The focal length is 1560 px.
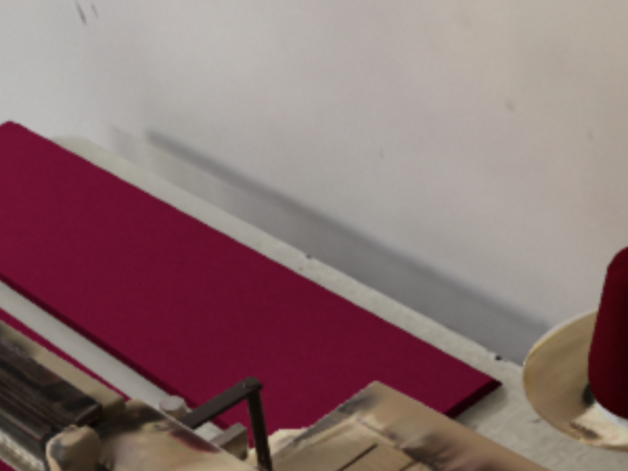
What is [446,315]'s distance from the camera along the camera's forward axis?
1021 millimetres

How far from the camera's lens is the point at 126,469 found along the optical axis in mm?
432

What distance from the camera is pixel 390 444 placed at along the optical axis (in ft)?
1.799

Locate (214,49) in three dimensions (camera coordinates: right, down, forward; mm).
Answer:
(-69, -130, 1098)

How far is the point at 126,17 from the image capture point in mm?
1175

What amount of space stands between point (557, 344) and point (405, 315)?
209 mm

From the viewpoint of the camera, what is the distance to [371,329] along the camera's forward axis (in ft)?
2.989

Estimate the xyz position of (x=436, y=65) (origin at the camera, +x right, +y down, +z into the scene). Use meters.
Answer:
(0.072, -0.099, 0.913)

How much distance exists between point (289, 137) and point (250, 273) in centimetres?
13.2

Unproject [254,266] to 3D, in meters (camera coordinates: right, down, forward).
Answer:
(-0.038, 0.020, 0.986)

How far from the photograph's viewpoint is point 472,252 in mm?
968

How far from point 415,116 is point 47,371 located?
52.7cm

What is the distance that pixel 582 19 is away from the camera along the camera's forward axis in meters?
0.802

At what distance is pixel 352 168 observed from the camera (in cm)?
103.0

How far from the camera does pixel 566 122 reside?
847 mm
